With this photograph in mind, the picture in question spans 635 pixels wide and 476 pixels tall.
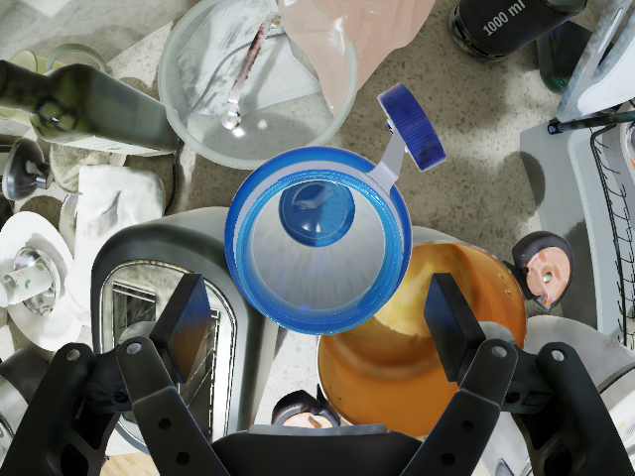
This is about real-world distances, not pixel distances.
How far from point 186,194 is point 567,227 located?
55.5 centimetres

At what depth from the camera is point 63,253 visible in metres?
0.364

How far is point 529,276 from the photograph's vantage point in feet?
0.861

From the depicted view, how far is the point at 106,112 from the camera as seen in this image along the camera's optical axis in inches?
8.58

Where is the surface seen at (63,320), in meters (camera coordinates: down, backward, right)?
(0.135, -0.404, -0.412)

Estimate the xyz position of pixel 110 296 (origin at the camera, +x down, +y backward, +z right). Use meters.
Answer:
(0.045, -0.214, -0.160)

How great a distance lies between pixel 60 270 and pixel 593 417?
58.9cm

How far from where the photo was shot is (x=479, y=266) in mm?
359

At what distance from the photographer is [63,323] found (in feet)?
1.320

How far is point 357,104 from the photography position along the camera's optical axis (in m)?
0.375

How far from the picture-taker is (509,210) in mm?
397

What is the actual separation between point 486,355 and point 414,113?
0.168 meters

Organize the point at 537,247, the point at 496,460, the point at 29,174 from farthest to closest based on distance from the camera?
the point at 29,174, the point at 496,460, the point at 537,247

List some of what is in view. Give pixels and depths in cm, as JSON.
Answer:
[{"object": "blue water bottle", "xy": [309, 251], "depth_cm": 36.3}, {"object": "dark bottle", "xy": [52, 101], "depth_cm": 16.4}]

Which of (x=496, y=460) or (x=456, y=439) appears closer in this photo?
(x=456, y=439)

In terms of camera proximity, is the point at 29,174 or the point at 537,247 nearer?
the point at 537,247

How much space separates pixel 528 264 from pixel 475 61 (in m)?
0.289

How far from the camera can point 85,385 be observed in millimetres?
68
